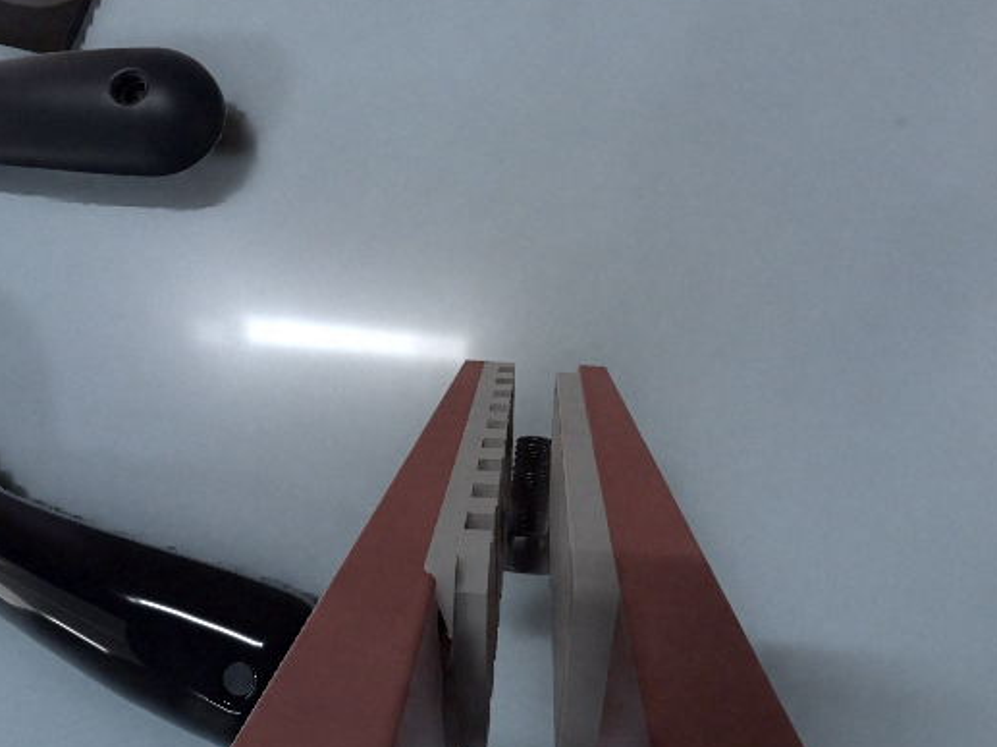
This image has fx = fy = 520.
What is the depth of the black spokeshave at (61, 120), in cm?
9.6
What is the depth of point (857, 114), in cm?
10.9
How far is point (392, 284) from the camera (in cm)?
10.5
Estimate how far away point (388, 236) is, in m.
0.107
